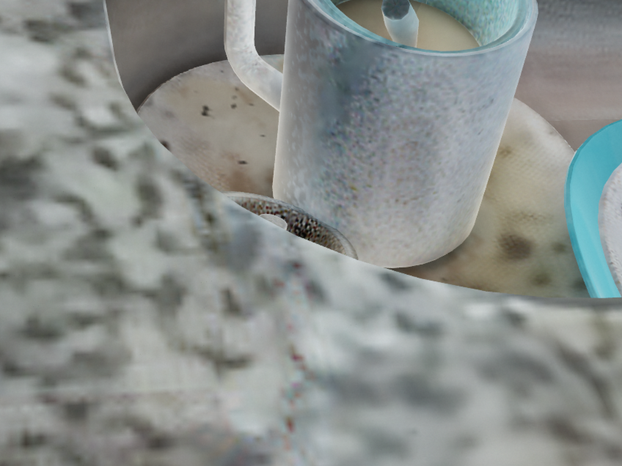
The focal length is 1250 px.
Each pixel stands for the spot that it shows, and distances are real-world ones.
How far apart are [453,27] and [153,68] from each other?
13.1cm

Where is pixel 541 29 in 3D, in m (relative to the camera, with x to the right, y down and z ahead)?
(0.106, -0.093, 0.569)

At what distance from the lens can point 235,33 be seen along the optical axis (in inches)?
18.20

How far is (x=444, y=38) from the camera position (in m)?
0.448

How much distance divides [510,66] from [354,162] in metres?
0.061

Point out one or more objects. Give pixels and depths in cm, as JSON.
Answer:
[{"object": "mug", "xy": [433, 141], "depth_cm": 41.2}]

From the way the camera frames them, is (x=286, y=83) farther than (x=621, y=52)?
No

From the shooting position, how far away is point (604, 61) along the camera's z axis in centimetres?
57.7

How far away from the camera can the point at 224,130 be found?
19.69 inches

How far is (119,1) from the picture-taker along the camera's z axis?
475mm

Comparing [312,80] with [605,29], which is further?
[605,29]

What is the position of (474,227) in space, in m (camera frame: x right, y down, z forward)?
(0.063, -0.002, 0.476)

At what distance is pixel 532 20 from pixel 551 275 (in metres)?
0.095

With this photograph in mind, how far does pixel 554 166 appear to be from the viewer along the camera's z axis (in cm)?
50.0

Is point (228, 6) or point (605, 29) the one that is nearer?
point (228, 6)

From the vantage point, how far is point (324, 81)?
0.408 meters

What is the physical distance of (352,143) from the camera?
1.365ft

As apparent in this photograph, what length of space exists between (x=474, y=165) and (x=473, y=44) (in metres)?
0.048
